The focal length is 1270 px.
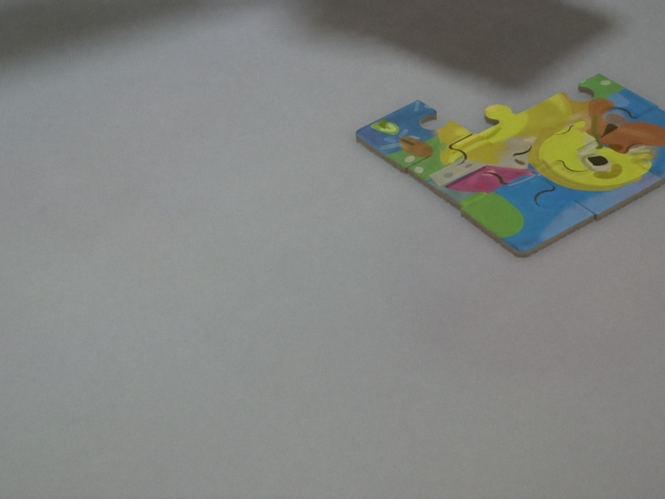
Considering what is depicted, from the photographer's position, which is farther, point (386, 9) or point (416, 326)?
point (386, 9)

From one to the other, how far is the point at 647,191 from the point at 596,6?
122mm

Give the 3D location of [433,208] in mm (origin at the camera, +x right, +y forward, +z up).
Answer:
(33, 411, 13)

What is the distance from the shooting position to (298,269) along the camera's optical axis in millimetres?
392

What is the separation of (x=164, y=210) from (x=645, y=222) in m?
0.156

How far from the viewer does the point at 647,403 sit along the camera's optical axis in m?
0.338

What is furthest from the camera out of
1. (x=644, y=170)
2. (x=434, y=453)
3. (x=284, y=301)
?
(x=644, y=170)

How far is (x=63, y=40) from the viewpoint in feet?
1.686

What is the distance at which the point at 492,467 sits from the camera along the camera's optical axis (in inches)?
12.82

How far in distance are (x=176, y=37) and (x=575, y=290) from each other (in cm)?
21.3

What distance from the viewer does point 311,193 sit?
0.422 meters

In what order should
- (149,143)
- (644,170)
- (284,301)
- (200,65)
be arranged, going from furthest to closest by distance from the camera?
(200,65) → (149,143) → (644,170) → (284,301)

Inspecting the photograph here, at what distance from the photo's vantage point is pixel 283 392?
0.352 metres

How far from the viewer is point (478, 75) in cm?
47.0

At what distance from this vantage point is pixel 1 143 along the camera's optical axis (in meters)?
0.459

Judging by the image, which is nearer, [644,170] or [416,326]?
[416,326]

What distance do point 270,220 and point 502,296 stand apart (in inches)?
3.27

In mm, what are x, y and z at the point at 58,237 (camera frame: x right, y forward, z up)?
(-89, 414, 4)

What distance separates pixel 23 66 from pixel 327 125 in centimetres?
13.2

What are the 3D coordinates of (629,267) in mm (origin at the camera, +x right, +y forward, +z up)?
(89, 381, -6)

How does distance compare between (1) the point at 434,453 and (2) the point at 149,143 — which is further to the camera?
(2) the point at 149,143

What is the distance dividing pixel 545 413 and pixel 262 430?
7.6 cm

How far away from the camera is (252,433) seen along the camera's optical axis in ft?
1.119
